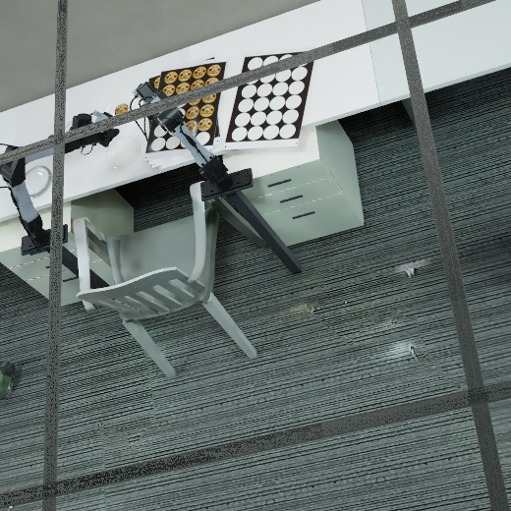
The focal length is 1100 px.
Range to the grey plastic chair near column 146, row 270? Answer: 452 cm.
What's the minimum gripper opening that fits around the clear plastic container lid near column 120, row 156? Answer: 15 cm.
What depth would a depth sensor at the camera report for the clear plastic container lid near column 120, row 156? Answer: 447 cm.
